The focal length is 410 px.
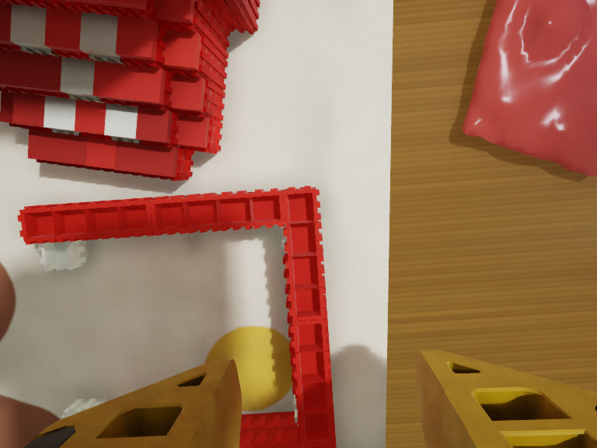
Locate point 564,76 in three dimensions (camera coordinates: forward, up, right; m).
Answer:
(0.335, 0.120, 0.217)

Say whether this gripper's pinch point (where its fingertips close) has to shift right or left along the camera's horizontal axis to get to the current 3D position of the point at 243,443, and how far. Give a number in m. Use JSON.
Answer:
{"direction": "left", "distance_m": 0.020}

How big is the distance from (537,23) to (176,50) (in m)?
0.350

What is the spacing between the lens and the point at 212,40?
0.312ft

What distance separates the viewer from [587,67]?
33.5 cm

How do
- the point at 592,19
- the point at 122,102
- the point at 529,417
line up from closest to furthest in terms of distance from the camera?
the point at 529,417
the point at 122,102
the point at 592,19

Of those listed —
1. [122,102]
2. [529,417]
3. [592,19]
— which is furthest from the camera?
[592,19]

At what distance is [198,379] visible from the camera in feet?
0.269

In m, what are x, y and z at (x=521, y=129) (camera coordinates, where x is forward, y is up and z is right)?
(0.342, 0.079, 0.187)

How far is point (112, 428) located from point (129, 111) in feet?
0.215

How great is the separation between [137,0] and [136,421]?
0.076 m

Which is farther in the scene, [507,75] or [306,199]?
[507,75]

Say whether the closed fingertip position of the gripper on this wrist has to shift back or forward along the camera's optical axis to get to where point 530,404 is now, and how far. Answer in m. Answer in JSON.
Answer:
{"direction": "back", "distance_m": 0.025}

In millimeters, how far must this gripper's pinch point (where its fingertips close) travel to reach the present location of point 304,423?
21

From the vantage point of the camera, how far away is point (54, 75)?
0.088 m

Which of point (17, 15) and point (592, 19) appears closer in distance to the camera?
point (17, 15)

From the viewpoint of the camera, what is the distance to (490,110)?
0.343 metres

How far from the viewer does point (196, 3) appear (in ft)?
0.272

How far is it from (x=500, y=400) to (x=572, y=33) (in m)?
0.373

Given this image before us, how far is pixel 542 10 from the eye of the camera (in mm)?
330

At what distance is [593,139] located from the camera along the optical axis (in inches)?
13.51

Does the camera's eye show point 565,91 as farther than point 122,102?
Yes

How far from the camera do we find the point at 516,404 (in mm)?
69

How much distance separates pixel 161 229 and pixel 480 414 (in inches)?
2.99

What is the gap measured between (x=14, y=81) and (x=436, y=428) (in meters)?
0.112

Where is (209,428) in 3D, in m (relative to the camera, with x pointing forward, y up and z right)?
(0.069, -0.034, -0.015)

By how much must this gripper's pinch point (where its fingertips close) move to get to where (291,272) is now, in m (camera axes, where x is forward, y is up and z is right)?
(0.006, 0.021, -0.008)
